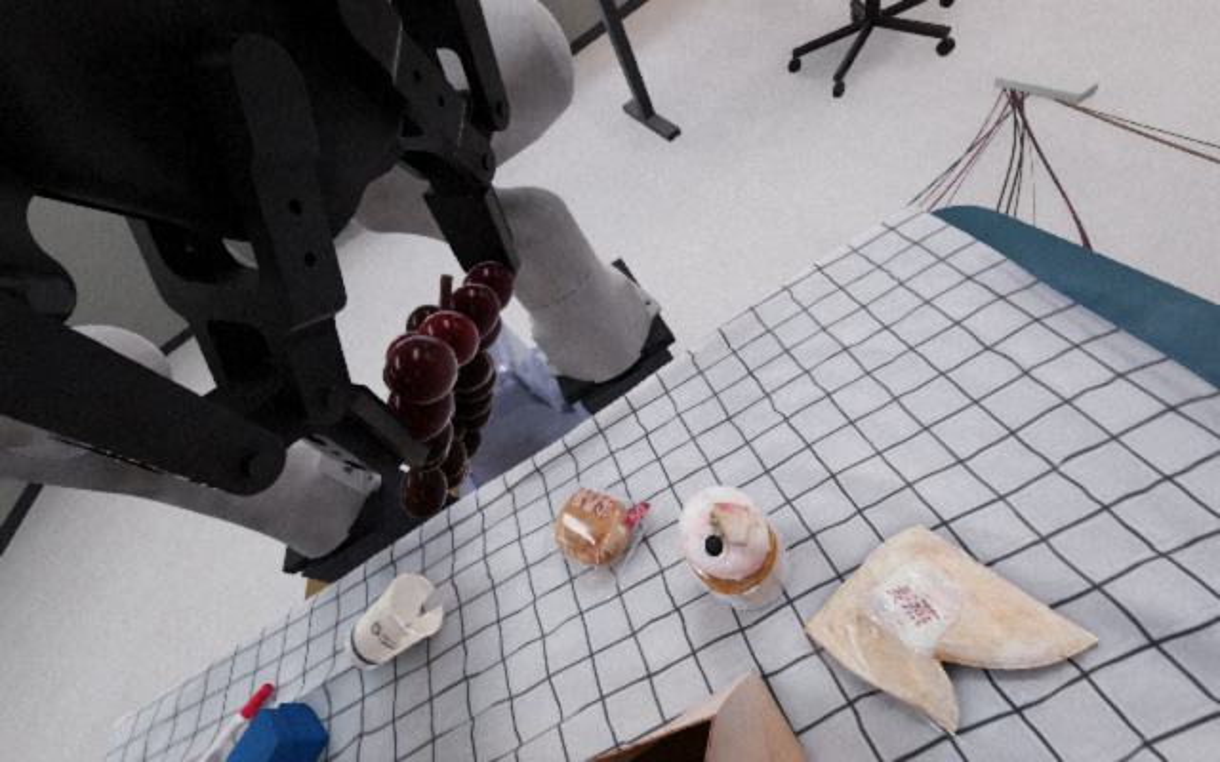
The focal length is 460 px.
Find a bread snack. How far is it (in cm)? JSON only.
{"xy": [597, 521], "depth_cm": 46.0}
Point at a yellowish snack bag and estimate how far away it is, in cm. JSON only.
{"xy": [864, 625], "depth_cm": 34.0}
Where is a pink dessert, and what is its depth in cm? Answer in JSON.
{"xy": [736, 526], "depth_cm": 33.5}
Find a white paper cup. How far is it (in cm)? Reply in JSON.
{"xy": [412, 589], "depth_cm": 55.1}
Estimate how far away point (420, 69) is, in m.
0.102
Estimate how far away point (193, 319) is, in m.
0.091
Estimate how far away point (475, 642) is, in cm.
50.3
